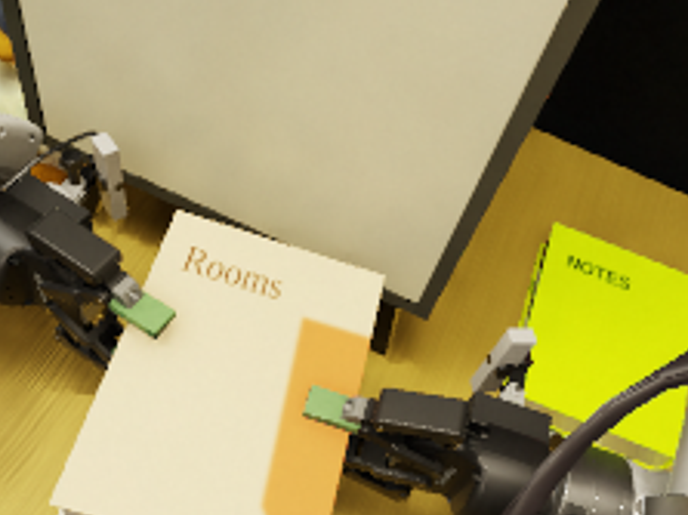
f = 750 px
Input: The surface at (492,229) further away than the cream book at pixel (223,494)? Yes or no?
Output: Yes.
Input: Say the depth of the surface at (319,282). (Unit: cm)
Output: The depth is 56.6 cm.
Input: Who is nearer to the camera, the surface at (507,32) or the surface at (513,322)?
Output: The surface at (507,32) is nearer the lens.
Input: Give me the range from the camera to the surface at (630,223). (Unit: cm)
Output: I'd say 95.6 cm.
